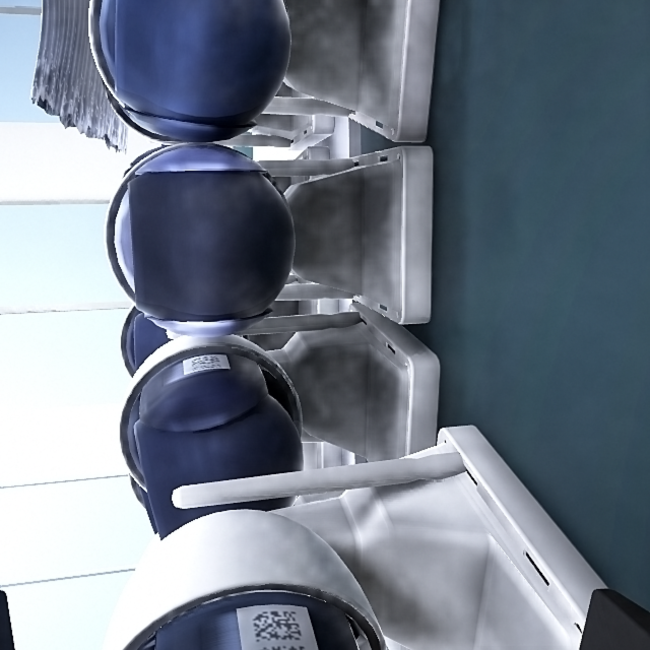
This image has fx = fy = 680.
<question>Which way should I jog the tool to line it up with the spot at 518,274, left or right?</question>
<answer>right</answer>
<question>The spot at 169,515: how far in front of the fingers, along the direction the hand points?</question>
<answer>approximately 20.5 cm</answer>
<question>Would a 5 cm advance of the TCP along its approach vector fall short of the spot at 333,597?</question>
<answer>yes</answer>
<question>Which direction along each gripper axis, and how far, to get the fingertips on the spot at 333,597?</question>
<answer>0.9 cm right, then 11.1 cm down, then 12.5 cm forward</answer>
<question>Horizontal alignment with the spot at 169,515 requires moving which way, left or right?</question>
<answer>left</answer>
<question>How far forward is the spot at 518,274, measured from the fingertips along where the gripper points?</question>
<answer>approximately 21.3 cm</answer>
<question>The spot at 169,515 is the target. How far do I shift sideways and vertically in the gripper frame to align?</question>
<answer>7.3 cm left, then 13.2 cm down</answer>
